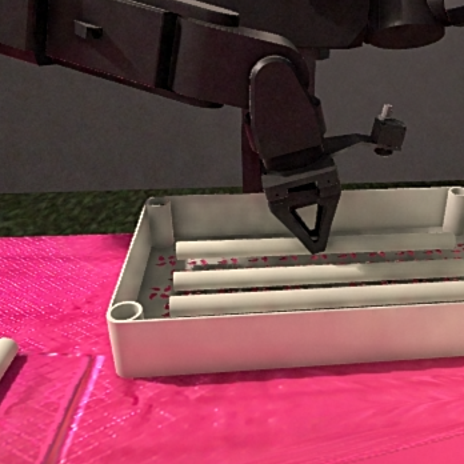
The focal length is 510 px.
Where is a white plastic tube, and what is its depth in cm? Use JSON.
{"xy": [218, 248], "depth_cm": 50.2}
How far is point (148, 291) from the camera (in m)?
0.481
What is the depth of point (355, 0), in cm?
75.4
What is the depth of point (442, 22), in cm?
76.6
